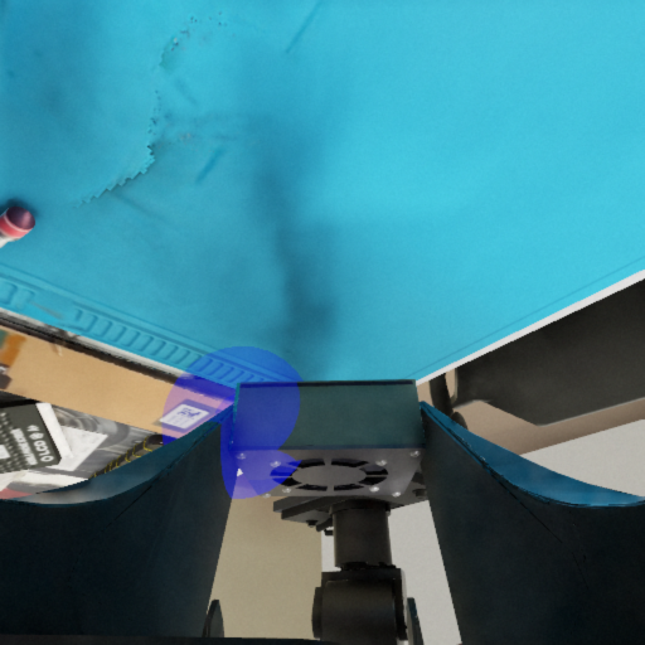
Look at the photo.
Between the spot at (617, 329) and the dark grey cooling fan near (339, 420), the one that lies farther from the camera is the spot at (617, 329).
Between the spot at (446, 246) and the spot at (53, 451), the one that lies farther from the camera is the spot at (53, 451).
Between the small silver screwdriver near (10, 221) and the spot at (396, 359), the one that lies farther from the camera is the spot at (396, 359).
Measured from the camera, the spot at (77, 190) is 14.1 centimeters away.
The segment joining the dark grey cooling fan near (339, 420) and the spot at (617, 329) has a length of 84.8 centimeters.
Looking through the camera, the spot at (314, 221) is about 15.3 centimeters away.
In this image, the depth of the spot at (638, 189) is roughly 14.4 centimeters.
